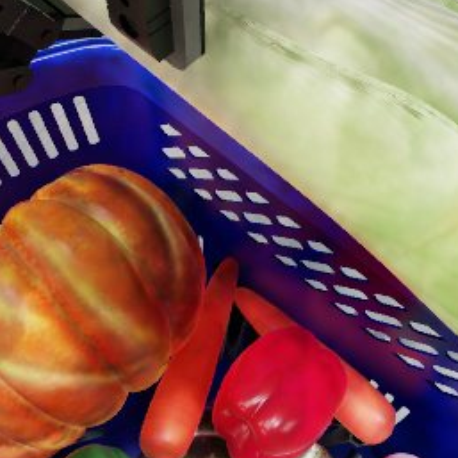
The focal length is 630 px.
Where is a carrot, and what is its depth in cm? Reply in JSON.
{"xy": [171, 425], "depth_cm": 41.5}
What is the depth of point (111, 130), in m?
0.486
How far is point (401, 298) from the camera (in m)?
0.386
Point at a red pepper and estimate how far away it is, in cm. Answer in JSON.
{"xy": [291, 407], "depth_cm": 41.3}
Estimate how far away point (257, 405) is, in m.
0.413
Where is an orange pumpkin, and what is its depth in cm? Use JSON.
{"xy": [77, 325], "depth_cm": 37.5}
